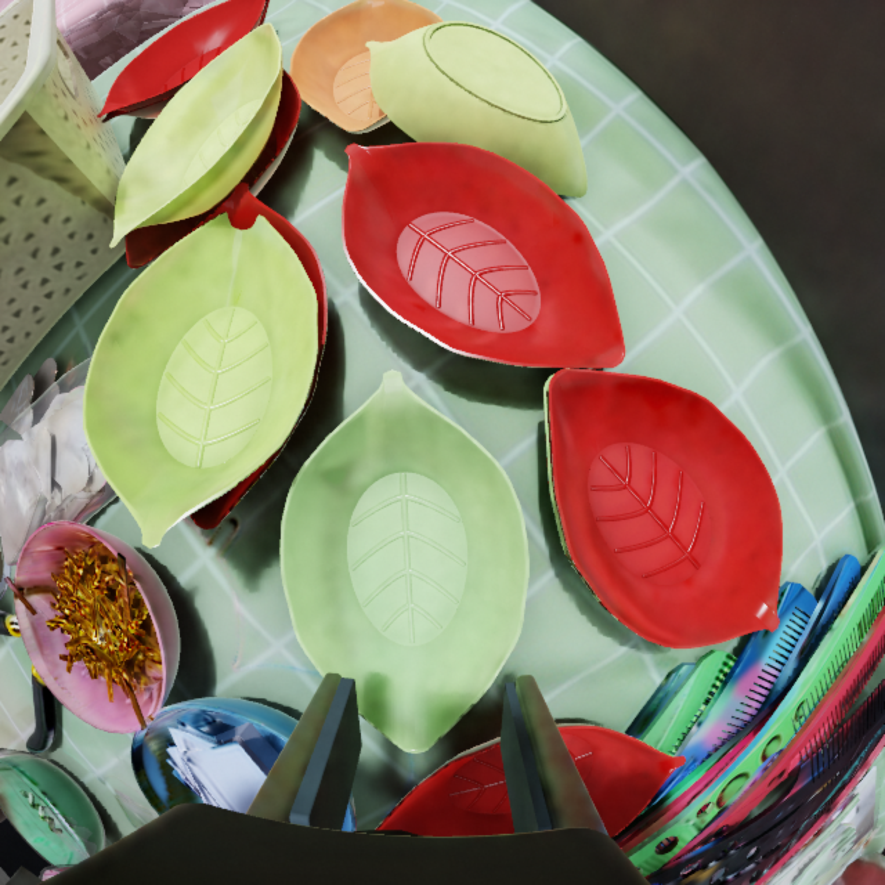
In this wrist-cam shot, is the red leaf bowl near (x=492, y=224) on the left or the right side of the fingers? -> right
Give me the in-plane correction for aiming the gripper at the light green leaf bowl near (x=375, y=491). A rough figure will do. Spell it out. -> two centimetres left, four centimetres up
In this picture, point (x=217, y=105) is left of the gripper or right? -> left
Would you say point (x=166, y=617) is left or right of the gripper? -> left
